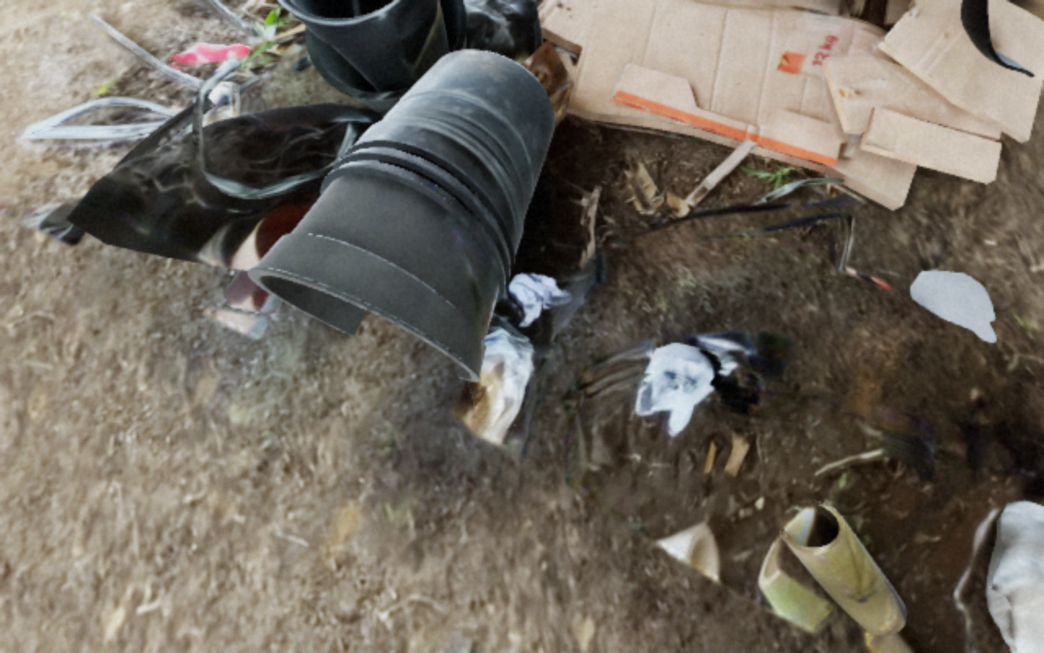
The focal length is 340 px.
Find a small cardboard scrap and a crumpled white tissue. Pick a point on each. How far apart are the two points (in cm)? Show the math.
Small cardboard scrap: pixel (968, 164), depth ≈ 34.6 cm
Crumpled white tissue: pixel (527, 297), depth ≈ 31.1 cm
Difference in the image plane ≈ 46.5 cm
Depth difference = 34.6 - 31.1 = 3.5 cm
Distance = √(difference in the image plane² + depth difference²) = √(46.5² + 3.5²) = 46.6 cm
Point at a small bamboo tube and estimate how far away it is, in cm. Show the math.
Location: (867, 608)
Edge pixels: (824, 589), (870, 555)
Size in the image = √((870 - 824)² + (589 - 555)²) = 57 px
True size ≈ 4.5 cm
Depth = focal length × true size / size in the image = 340 × 4.5 / 57 = 26.8 cm
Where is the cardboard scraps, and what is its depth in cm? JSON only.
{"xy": [860, 95], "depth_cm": 36.2}
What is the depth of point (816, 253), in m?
0.337
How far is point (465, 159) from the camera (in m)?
0.214
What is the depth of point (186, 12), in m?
0.410
